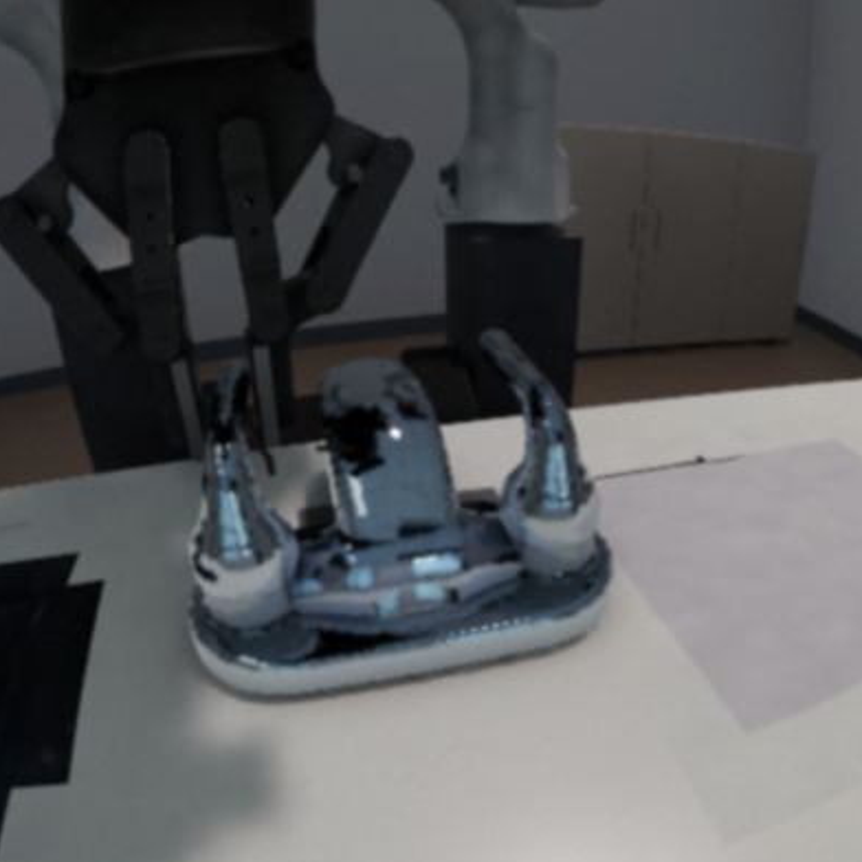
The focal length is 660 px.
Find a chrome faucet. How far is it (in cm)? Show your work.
Location: (249, 599)
Edge pixels: (191, 535), (597, 490)
Size in pixels = sqrt((597 - 191)**2 + (535 - 490)**2) = 408 px
Actual size ~ 12.0 cm
Depth = focal length * actual size / size in pixels = 660 * 12.0 / 408 = 19.4 cm
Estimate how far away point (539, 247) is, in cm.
76.6
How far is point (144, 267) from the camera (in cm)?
16.1
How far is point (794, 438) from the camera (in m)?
0.318
